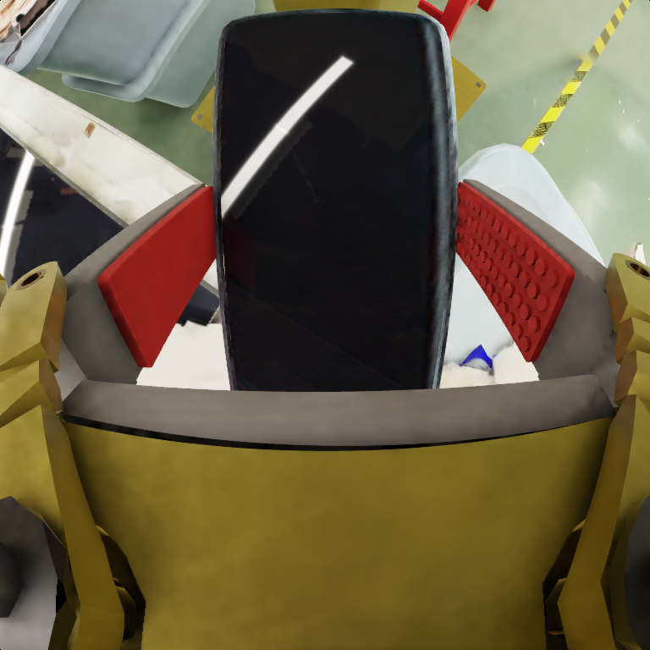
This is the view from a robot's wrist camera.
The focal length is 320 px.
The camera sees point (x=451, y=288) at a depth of 9.2cm.
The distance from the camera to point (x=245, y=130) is 8.0cm.
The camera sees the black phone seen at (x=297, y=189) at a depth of 8.5cm.
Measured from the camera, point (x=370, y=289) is 9.3cm away.
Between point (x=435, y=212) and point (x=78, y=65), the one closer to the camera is point (x=435, y=212).
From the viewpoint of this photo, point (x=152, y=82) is 51.5cm away.
